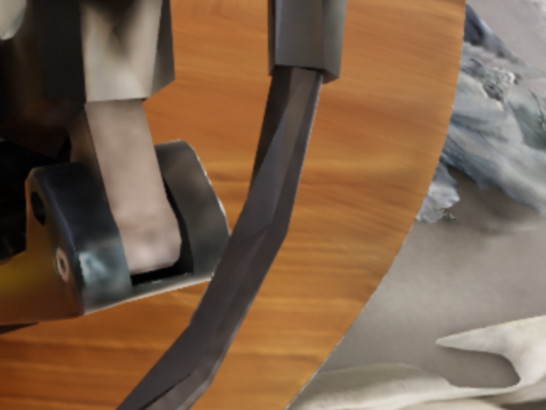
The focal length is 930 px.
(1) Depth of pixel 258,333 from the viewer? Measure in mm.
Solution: approximately 267 mm
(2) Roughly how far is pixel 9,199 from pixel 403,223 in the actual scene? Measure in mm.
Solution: approximately 143 mm
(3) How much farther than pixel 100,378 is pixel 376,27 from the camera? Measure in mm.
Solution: approximately 147 mm
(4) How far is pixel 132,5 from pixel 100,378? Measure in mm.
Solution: approximately 135 mm
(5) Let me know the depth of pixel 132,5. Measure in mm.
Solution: approximately 134 mm
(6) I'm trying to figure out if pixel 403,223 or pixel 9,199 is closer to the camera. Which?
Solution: pixel 9,199
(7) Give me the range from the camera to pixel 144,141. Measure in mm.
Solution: approximately 140 mm
